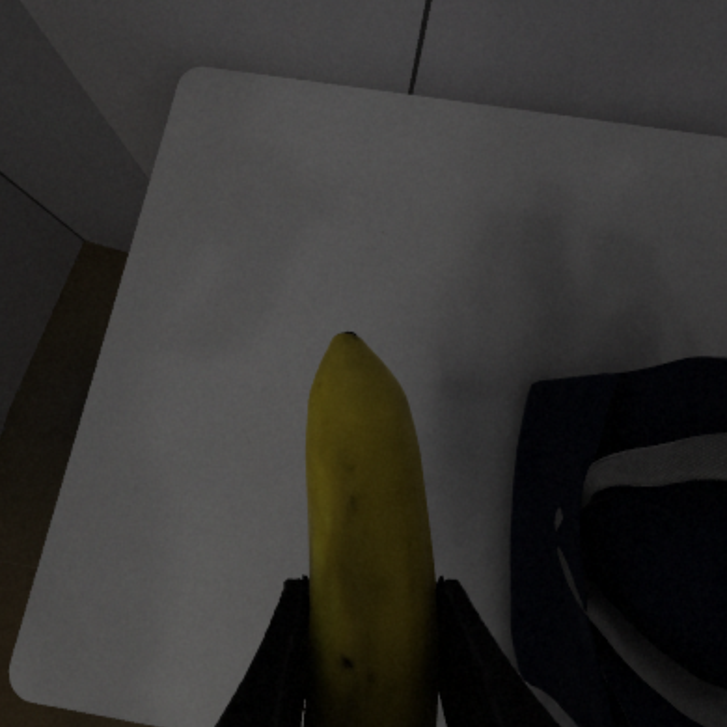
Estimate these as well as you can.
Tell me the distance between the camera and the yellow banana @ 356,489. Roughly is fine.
roughly 11 cm

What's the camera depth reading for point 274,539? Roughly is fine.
roughly 38 cm

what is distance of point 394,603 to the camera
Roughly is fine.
roughly 10 cm

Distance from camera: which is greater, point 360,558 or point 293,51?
point 293,51

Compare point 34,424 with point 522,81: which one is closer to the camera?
point 522,81

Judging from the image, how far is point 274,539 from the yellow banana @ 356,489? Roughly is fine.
roughly 30 cm

